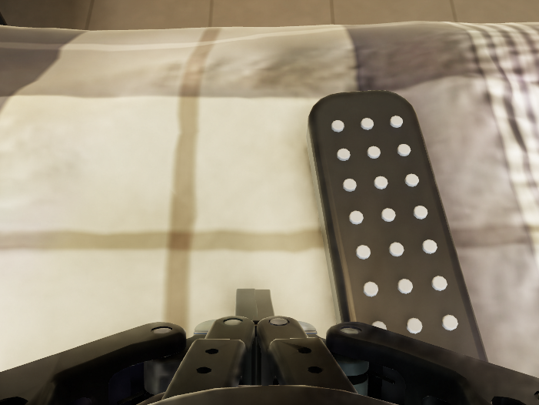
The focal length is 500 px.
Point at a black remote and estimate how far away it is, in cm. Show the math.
Pixel: (354, 192)
Edges: (324, 253), (446, 217)
Span in pixels = √((446 − 324)² + (253 − 217)²) = 127 px
Actual span ≈ 4.7 cm
Distance = focal length × actual span / span in pixels = 500 × 4.7 / 127 = 18.5 cm
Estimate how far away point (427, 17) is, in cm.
129.0
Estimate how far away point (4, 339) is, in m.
0.176
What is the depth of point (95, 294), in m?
0.186
